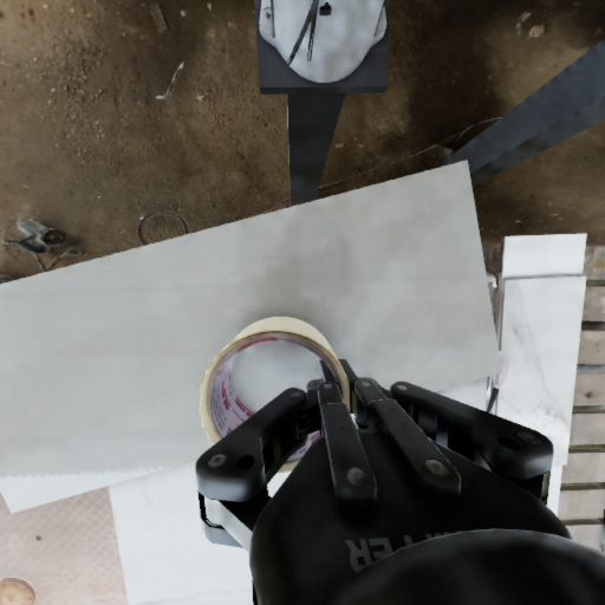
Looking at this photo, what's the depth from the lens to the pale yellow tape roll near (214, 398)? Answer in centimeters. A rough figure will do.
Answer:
13cm.
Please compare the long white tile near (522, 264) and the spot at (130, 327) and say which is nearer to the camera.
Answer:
The spot at (130, 327).
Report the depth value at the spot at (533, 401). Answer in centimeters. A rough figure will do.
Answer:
52cm.
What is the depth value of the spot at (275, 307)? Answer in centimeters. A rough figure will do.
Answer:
19cm.
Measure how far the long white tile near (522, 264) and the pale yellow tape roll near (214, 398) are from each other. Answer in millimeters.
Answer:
680mm.
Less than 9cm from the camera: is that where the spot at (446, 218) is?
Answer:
No.
